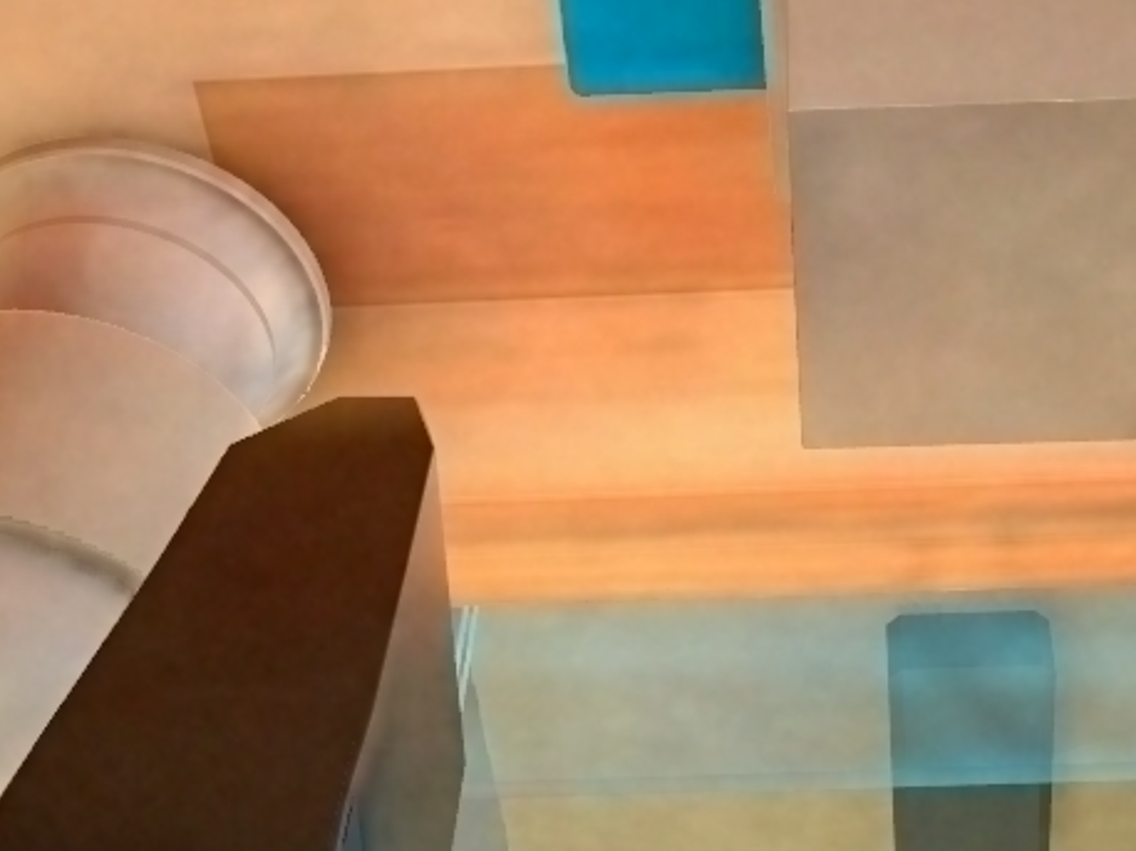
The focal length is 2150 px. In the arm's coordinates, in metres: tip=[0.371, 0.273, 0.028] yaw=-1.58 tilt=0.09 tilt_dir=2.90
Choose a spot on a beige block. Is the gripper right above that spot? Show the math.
Beige block: pixel (980, 212)
Going straight down, the gripper lands at: (806, 308)
Gap right in the picture ≈ 0.011 m
Gap up in the picture ≈ 0.008 m
Picture right, in the arm's axes = (cos(yaw), sin(yaw)) = (cos(-1.58), sin(-1.58)) = (-0.009, -1.000)
Picture up, in the arm's axes = (-sin(yaw), cos(yaw)) = (1.000, -0.009)
Move = gap right · picture right + gap up · picture up = 0.011 · (-0.009, -1.000) + 0.008 · (1.000, -0.009) = (0.008, -0.011) m
New position = tip + move = (0.371, 0.273) + (0.008, -0.011) = (0.379, 0.262) m
Length of the move = √(0.008² + (-0.011)²) = 0.014 m
Lined up (within 0.02 m)? 0.014 < 0.02, so yes
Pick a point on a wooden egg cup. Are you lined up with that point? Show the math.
Wooden egg cup: pixel (38, 281)
Going straight down, the gripper lands at: (806, 308)
Gap right in the picture ≈ -0.077 m
Gap up in the picture ≈ -0.045 m
Picture right, in the arm's axes = (cos(yaw), sin(yaw)) = (cos(-1.58), sin(-1.58)) = (-0.009, -1.000)
Picture up, in the arm's axes = (-sin(yaw), cos(yaw)) = (1.000, -0.009)
Move = gap right · picture right + gap up · picture up = -0.077 · (-0.009, -1.000) + (-0.045) · (1.000, -0.009) = (-0.044, 0.077) m
New position = tip + move = (0.371, 0.273) + (-0.044, 0.077) = (0.327, 0.350) m
Length of the move = √((-0.044)² + 0.077²) = 0.089 m
Lined up (within 0.02 m)? 0.089 ≥ 0.02, so no
